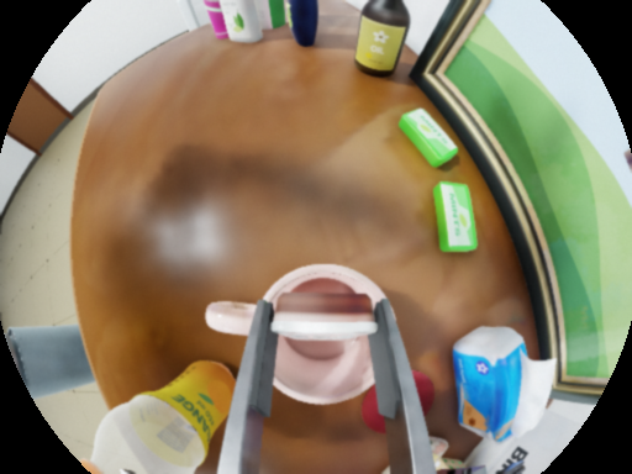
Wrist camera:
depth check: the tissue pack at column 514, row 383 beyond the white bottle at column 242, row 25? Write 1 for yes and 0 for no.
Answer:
0
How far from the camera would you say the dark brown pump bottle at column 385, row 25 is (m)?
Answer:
Looks like 0.196 meters.
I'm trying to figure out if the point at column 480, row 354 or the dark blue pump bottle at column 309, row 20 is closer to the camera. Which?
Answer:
Pretty sure it's the point at column 480, row 354.
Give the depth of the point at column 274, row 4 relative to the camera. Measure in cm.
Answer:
28.0 centimeters from the camera.
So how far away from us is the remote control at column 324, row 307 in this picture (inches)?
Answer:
It's about 3.9 inches away.
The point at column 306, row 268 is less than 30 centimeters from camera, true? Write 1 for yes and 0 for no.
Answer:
1
